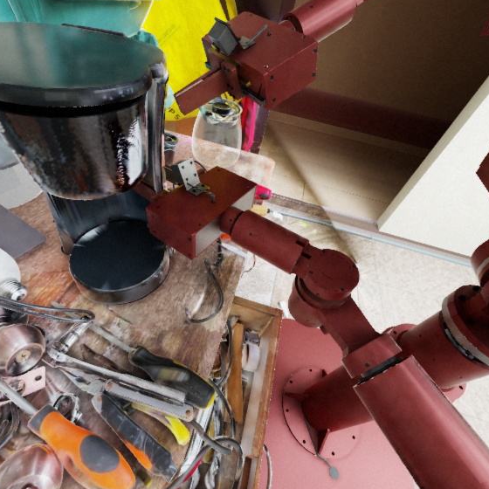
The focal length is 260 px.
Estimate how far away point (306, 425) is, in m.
0.78
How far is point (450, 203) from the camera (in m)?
1.48
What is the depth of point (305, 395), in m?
0.79
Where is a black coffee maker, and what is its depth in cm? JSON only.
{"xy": [73, 138], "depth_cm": 19.0}
